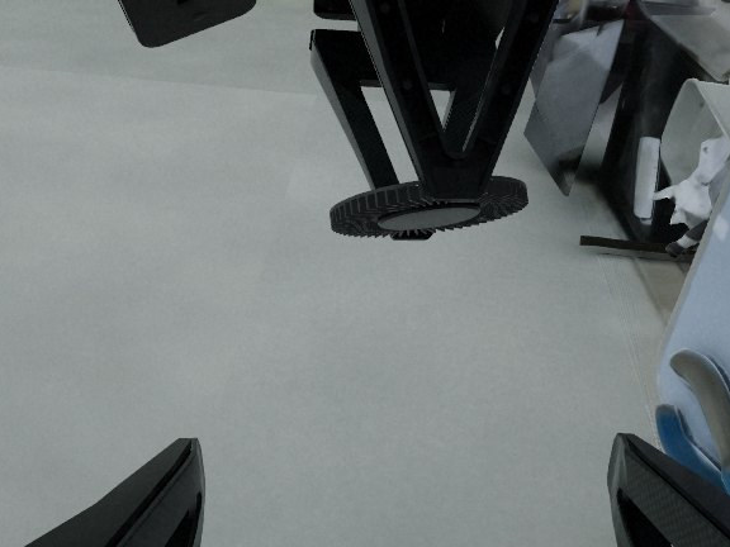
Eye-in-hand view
**Question:** What's the camera depth reading for the black round fan impeller near (366, 215)?
(a) 200 mm (b) 123 mm
**Answer:** (a) 200 mm

**Question:** If you measured from the camera, would the point at (541, 33) or the point at (205, 27) be closer?
(a) the point at (541, 33) (b) the point at (205, 27)
**Answer:** (a) the point at (541, 33)

**Question:** The point at (530, 24) — depth?
(a) 349 mm (b) 662 mm (c) 184 mm
**Answer:** (c) 184 mm

**Question:** What's the range from the camera to the point at (413, 91)?
(a) 728 mm (b) 369 mm (c) 187 mm
**Answer:** (c) 187 mm

**Question:** How far back from the lens is the point at (725, 477)?
(a) 313 mm (b) 156 mm
**Answer:** (a) 313 mm

